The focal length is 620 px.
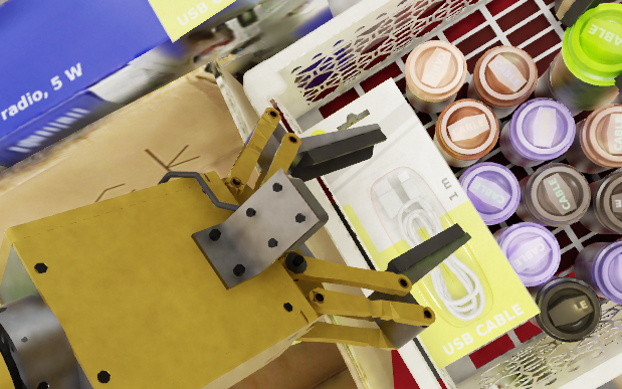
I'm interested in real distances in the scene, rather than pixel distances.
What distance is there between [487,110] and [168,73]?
255 millimetres

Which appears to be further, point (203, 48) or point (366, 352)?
point (203, 48)

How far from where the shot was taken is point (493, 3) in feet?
1.993

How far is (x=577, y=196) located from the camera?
49.5 cm

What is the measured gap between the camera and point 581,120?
569 millimetres

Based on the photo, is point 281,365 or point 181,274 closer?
point 181,274

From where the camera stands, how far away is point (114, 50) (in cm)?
44.1

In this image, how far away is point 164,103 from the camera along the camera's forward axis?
0.462 metres

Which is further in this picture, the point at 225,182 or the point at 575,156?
the point at 575,156

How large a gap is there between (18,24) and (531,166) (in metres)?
0.437

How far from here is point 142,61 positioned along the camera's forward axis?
1.457 feet

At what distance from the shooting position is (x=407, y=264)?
0.320 m

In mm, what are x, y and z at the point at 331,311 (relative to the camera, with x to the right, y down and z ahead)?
(9, 51, 271)

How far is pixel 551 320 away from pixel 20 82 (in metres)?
0.439

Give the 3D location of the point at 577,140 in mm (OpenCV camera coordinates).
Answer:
(223, -45, 520)

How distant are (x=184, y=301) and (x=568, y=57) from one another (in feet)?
0.944

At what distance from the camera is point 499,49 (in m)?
0.508
